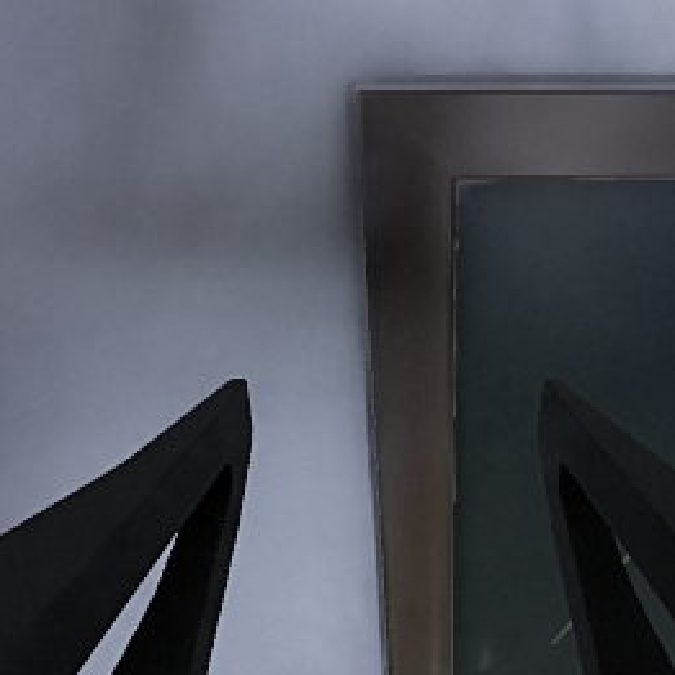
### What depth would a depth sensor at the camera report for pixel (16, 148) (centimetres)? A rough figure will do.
18 cm

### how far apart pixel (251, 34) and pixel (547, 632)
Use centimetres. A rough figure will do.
23 cm

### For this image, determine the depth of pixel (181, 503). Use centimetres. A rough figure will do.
9 cm

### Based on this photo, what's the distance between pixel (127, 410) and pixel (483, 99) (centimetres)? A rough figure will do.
15 cm

